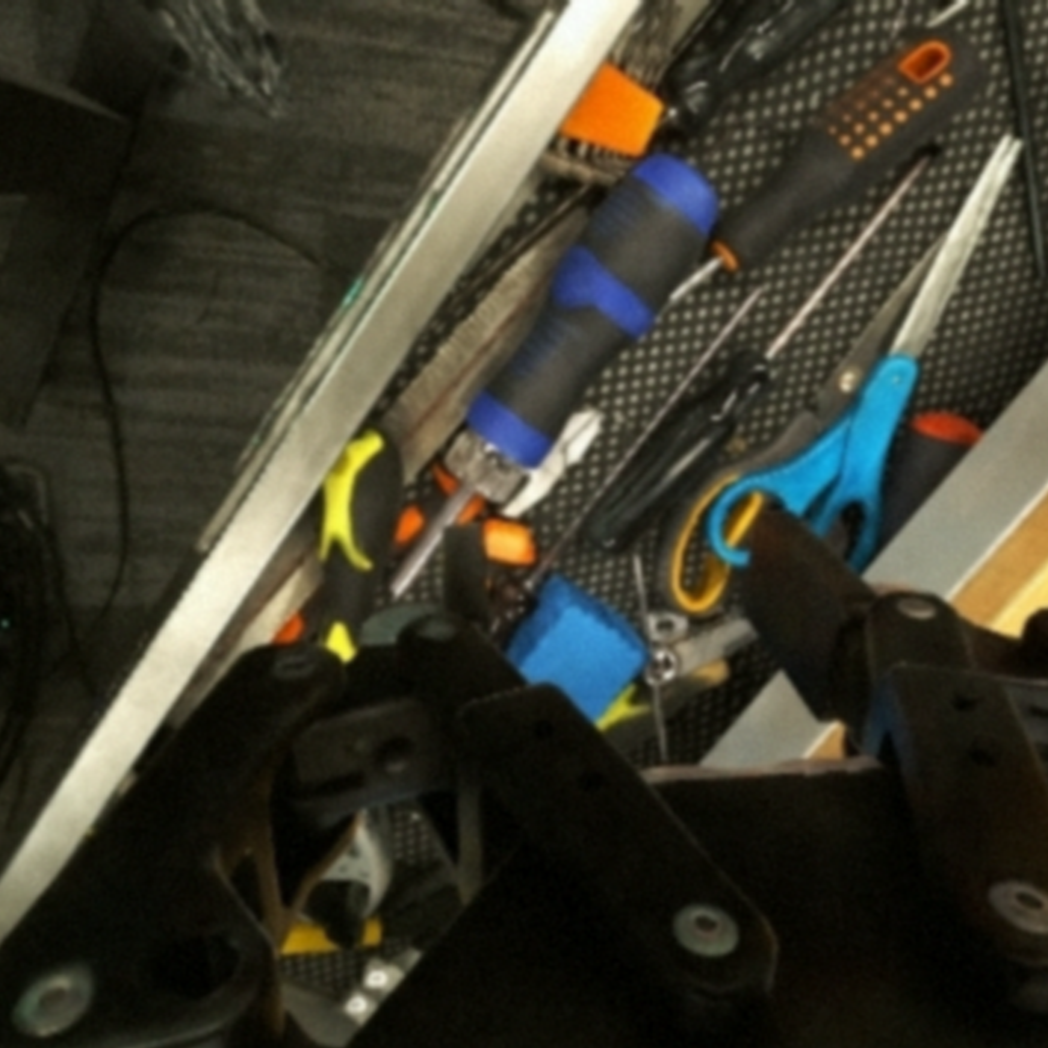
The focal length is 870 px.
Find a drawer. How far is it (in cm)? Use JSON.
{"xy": [293, 438], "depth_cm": 27.0}
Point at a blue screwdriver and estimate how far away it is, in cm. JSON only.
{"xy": [600, 326], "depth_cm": 29.3}
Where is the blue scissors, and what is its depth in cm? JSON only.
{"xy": [863, 432], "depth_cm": 34.9}
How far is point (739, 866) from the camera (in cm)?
8.1
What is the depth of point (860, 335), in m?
0.346
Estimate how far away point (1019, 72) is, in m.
0.320
